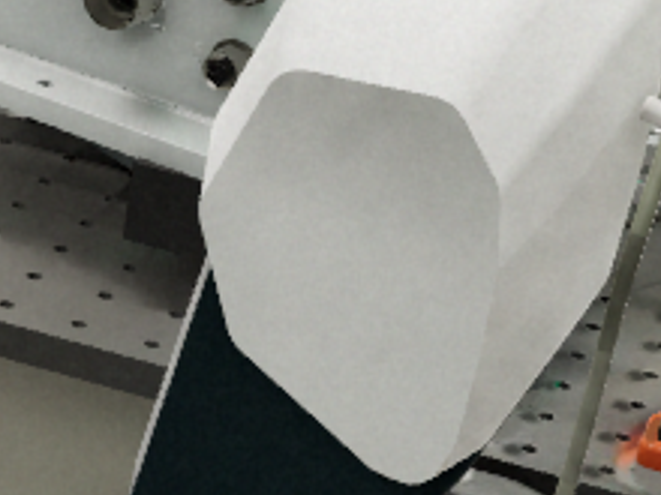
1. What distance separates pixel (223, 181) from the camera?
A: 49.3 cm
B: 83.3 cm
B
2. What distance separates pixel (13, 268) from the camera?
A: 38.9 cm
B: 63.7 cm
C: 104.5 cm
C
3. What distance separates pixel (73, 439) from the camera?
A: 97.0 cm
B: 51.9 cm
A
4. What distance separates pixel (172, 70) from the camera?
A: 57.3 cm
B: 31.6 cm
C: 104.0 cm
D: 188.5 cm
C
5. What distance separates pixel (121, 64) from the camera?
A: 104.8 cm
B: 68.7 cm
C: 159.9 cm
A
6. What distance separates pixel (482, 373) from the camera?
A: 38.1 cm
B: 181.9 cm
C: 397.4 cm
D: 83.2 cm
D
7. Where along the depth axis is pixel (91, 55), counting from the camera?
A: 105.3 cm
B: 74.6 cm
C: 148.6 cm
A
